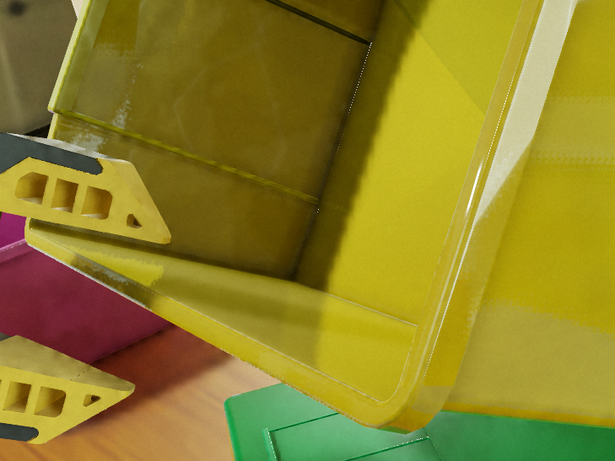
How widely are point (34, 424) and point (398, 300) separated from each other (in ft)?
0.59

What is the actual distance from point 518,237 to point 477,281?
0.86 inches

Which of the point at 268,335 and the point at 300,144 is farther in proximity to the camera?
the point at 300,144

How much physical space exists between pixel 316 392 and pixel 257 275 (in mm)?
282

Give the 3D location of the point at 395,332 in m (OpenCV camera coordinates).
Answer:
(0.035, 0.041, 0.413)

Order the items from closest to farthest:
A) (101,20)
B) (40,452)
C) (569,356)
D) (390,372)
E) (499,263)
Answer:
(499,263) → (569,356) → (390,372) → (101,20) → (40,452)

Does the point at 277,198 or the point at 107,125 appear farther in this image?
the point at 277,198

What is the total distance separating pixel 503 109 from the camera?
23.5 cm

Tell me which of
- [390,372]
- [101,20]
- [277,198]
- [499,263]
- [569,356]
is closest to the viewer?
[499,263]

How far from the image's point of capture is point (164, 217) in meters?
0.52

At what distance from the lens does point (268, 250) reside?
0.55m

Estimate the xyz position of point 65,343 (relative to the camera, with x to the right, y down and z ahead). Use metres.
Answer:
(-0.221, 0.103, 0.949)

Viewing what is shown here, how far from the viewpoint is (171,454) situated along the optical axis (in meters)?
0.81

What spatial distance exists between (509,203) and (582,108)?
38mm

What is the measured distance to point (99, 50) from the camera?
508 mm

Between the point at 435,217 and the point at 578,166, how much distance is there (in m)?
0.21

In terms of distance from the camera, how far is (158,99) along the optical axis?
20.42 inches

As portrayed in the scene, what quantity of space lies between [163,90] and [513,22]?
0.571 feet

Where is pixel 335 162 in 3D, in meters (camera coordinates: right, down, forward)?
(0.015, -0.037, 0.557)

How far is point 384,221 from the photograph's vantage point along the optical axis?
1.657 feet

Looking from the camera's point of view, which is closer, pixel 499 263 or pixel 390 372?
pixel 499 263

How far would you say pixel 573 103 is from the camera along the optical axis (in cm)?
25.5

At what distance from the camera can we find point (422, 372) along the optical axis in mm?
233
